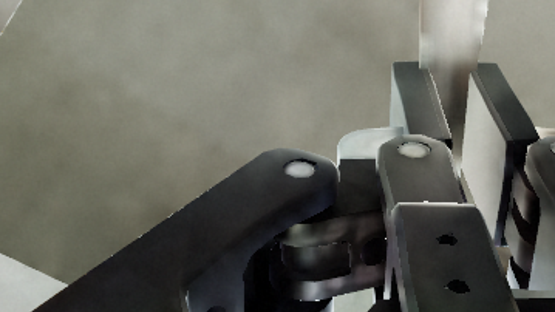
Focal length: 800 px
Relative to the camera, is the spot at <238, 128> farther off than the spot at <490, 65>?
yes
Taking depth into account, what's the distance between the spot at <238, 128> and the spot at <282, 229>? Answer in a sentence.
The distance of the spot at <238, 128> from the spot at <282, 229> is about 25 centimetres.
Which is further into the scene, the spot at <282, 229> or the spot at <483, 3>? Answer in a sentence.
Comparing how far the spot at <282, 229> and the spot at <483, 3> are from the camera, the farther is the spot at <483, 3>.
How far off is the spot at <520, 297> from whoever took this picture? Answer in a sentence.
Along the camera's viewing axis, the spot at <520, 297> is 10 centimetres out.
If you measured straight from the spot at <490, 65> to the spot at <520, 297> with a ruler, what would you get? Answer in a sentence.
The Euclidean distance from the spot at <490, 65> to the spot at <520, 297> measures 7 centimetres.
what depth is the spot at <328, 0> at
Answer in a sentence.
The spot at <328, 0> appears at a camera distance of 34 centimetres.
Say how far the spot at <483, 3> is from the spot at <125, 173>. Answer in a sentence.
The spot at <125, 173> lies at a distance from the spot at <483, 3> of about 25 centimetres.
